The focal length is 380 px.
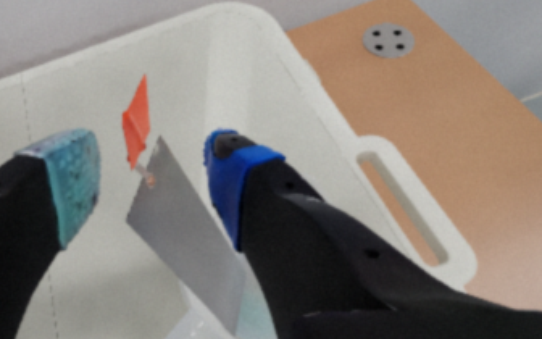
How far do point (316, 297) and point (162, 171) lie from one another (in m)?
0.11

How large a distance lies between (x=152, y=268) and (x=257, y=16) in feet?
0.90

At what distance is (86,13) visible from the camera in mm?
507

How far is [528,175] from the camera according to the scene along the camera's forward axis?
60.2 centimetres

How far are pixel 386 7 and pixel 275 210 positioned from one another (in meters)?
0.76

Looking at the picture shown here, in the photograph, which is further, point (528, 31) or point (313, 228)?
point (528, 31)

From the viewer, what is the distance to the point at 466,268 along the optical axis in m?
0.30

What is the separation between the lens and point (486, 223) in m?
0.56

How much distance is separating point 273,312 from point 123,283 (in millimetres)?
214

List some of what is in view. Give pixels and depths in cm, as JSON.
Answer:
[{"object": "metal plate", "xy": [160, 212], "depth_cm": 16.0}]

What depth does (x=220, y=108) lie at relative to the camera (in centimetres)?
34.7

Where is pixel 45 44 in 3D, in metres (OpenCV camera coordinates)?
(-0.338, -0.190, 0.511)

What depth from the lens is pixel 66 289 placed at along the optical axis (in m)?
0.26

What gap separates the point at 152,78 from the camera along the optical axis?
14.21 inches

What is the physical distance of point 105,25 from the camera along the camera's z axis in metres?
0.54

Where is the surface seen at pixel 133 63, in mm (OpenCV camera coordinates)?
(-142, -109, 369)

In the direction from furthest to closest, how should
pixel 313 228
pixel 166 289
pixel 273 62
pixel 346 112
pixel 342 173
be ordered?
pixel 346 112 → pixel 273 62 → pixel 342 173 → pixel 166 289 → pixel 313 228
